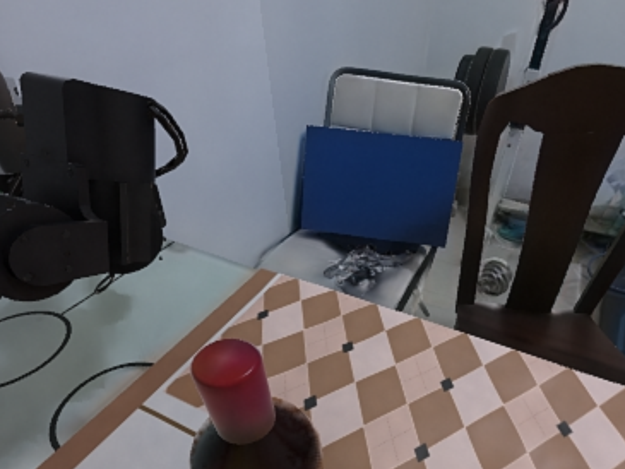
Operator: quick q: the spot at pixel column 380, row 399 farther from cam than the spot at pixel column 232, row 428? Return a boolean.
Robot: true
Operator: Is the spot at pixel column 117, row 184 more remote from the camera than the spot at pixel column 495, row 324? Return a boolean.
Robot: false
Operator: Camera distance of the spot at pixel column 291, row 344? (Unit: cm) Round it. Reply in plain English.
Robot: Looks like 44 cm.
Operator: Give me the range from the camera to the spot at pixel column 257, row 344. (Unit: cm) Round it. Reply in plain English.
Robot: Approximately 45 cm.
Operator: What's the range from the camera to the spot at pixel column 586, row 418? (Unit: cm) Round it. Reply in plain English.
Robot: It's about 32 cm away.
